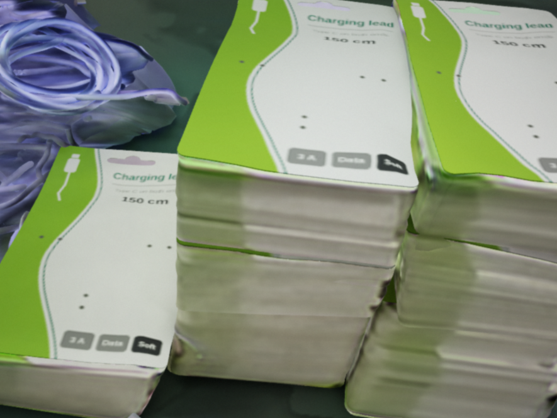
Measured from the camera, the coiled purple cable at pixel x=54, y=39 is 0.457 m away.
The straight-line distance between the spot at x=399, y=2 and the coiled purple cable at pixel x=54, y=39 is 0.231 m.
The camera is separated from the spot at x=399, y=2 by 0.402 m.
The distance separating the spot at x=416, y=80 and the spot at x=253, y=85 is roughly 0.081 m.
The spot at x=253, y=85 is at a depth of 0.325 m.
As far as I can tell, the spot at x=416, y=80 is 0.331 m from the camera.
